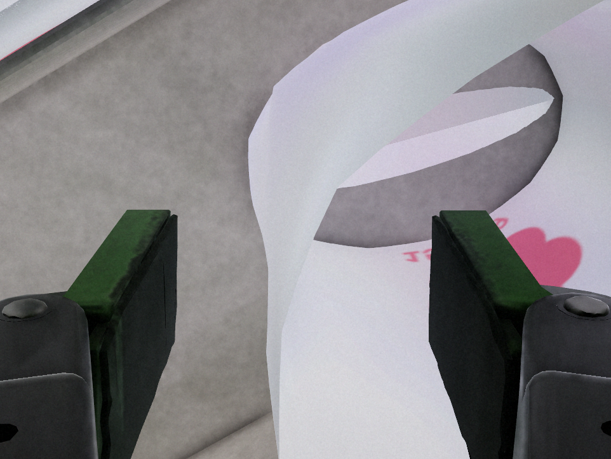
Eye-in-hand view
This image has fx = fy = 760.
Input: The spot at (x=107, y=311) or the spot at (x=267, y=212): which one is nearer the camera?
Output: spot at (x=107, y=311)
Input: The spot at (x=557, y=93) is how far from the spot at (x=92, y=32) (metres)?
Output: 0.144
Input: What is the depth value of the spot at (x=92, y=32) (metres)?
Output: 0.157
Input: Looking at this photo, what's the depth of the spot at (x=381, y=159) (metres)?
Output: 0.235
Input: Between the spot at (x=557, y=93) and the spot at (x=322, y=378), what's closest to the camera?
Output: spot at (x=322, y=378)
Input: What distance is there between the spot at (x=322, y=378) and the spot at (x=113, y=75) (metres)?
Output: 0.116
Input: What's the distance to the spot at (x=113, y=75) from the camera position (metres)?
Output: 0.222
